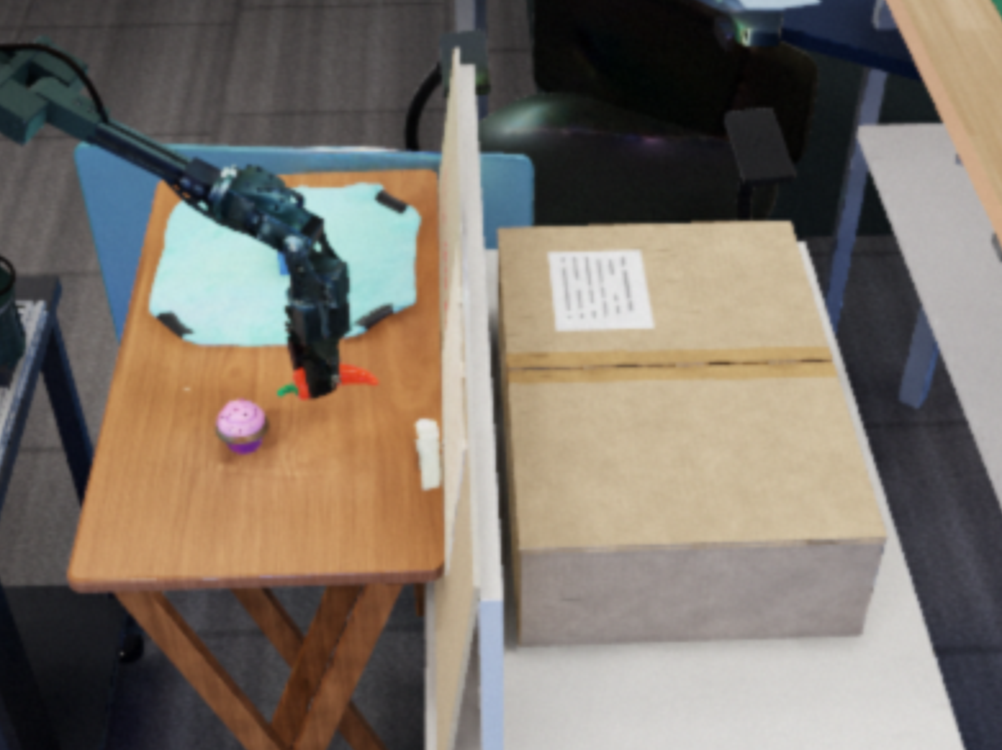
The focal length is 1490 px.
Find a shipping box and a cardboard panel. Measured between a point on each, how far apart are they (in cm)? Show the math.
Shipping box: at (730, 502), depth ≈ 134.9 cm
Cardboard panel: at (450, 658), depth ≈ 124.1 cm
Offset in the image plane ≈ 28.4 cm
Depth offset = 134.9 − 124.1 = 10.8 cm
Total distance = √(offset in the image plane² + depth offset²) = √(28.4² + 10.8²) = 30.4 cm
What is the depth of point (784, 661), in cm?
139.8
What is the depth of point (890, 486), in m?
2.413
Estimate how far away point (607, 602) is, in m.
1.365
